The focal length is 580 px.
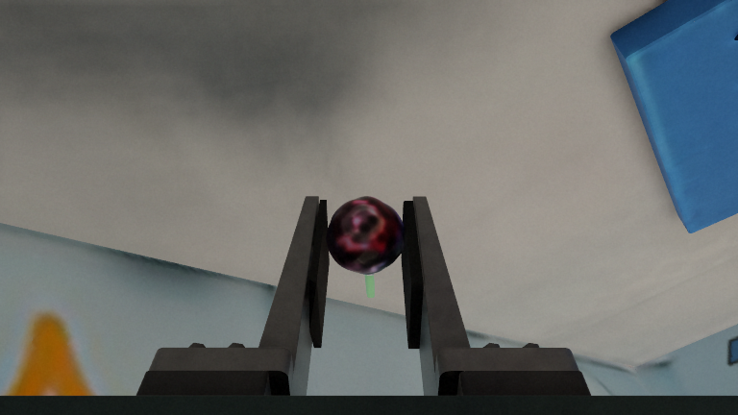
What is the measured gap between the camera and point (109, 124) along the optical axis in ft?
0.679

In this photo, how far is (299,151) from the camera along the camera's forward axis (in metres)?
0.241

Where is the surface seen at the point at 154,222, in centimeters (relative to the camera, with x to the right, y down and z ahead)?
(-9.7, 0.7, 25.9)

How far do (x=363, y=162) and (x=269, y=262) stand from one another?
3.51 inches

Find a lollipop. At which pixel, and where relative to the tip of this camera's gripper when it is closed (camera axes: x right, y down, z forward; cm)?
(356, 243), offset (-0.3, 0.3, -1.9)

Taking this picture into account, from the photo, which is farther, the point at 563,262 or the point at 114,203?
the point at 563,262

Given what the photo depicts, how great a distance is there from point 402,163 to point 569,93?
0.078m

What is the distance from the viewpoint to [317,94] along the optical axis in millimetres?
217

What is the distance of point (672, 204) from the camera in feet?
1.169

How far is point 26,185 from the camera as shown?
0.733 feet

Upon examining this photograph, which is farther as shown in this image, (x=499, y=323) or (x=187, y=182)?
(x=499, y=323)

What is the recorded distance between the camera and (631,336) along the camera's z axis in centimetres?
58.2

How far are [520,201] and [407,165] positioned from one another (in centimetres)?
8.2

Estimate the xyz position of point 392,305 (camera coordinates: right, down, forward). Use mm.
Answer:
(16, 66, 391)

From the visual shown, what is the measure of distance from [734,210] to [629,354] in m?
0.341

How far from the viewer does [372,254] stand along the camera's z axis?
6.51 inches

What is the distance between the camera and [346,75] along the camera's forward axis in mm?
212

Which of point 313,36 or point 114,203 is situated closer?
point 313,36
